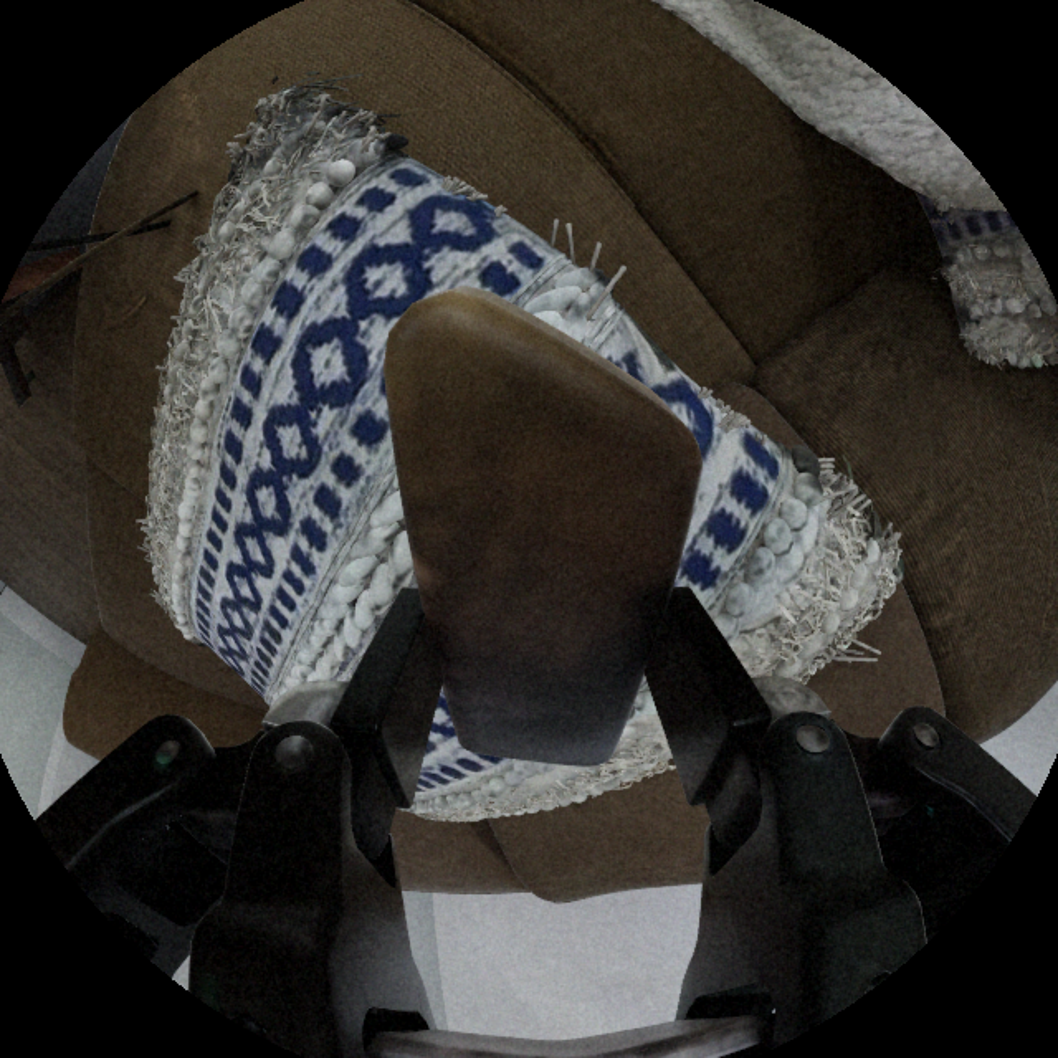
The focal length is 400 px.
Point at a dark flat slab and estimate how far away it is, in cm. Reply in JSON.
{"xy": [501, 470], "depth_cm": 4.7}
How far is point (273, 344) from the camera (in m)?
0.14
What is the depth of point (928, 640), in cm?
18.3
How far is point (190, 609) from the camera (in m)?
0.25
